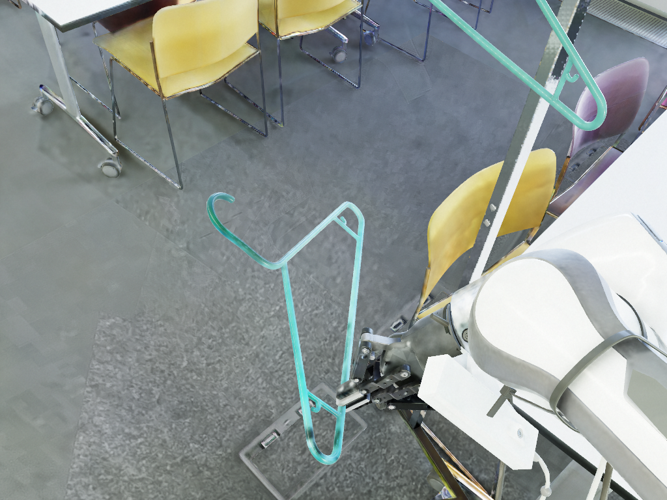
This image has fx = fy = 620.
> Tell me by how much point (544, 413) is farther from the camera than point (395, 374). Measure in m. Just the number.
0.527
> The teal hanger seen at (328, 461) — depth, in m? Just the number.
0.599
> From where the camera sits, does point (485, 395) lie nearer than point (563, 428)?
yes
> Estimate how far from the lens the clothes rack seen at (485, 239) is. Measure in m. Just the number.
1.109
> Report the depth value at point (522, 197). Measure in m. Just the number.
1.656
> which one is more distant point (322, 395) or point (578, 437)
point (322, 395)
